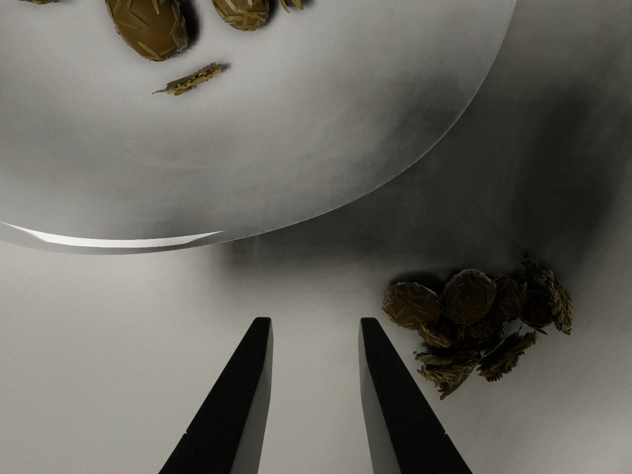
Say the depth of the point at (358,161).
135 mm.
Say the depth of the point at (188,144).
147 mm.
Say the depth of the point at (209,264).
185 mm.
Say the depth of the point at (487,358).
195 mm.
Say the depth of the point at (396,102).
132 mm.
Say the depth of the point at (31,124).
138 mm.
